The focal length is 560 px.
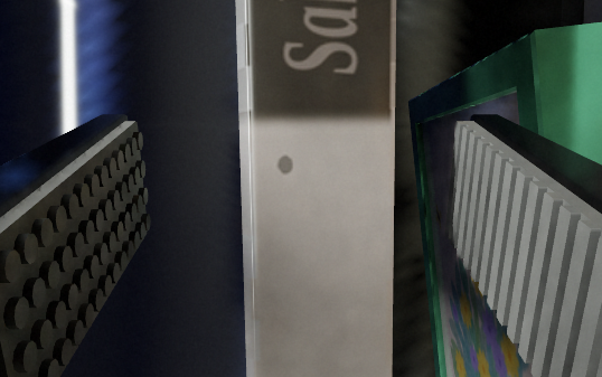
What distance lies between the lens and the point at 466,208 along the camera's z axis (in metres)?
0.09

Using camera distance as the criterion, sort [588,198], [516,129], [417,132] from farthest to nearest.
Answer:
[417,132] → [516,129] → [588,198]

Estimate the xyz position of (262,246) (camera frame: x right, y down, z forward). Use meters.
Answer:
(-0.006, 0.010, 0.092)

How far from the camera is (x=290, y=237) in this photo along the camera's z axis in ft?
0.30

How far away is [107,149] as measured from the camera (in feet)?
0.28

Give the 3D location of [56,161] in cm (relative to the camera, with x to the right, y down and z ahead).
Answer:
(-3.2, -0.3, 7.3)

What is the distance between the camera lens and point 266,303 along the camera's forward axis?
0.303 feet

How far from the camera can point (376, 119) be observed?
0.300 ft

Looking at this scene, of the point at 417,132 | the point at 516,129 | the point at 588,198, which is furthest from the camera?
the point at 417,132

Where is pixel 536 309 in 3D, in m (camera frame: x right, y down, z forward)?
(0.028, 0.014, 0.067)

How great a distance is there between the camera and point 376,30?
0.09 metres

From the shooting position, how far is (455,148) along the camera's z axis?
10.1 centimetres

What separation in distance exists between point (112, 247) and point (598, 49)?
0.11 m

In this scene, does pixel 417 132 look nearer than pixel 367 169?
No

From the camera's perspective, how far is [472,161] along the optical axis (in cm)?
9.2

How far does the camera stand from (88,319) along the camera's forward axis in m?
0.07

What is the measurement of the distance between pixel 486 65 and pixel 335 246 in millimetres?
89

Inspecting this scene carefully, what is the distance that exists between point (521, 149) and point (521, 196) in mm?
11

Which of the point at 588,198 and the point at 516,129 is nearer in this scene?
the point at 588,198

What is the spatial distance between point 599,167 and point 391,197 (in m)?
0.03

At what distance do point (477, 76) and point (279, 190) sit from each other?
0.10 m
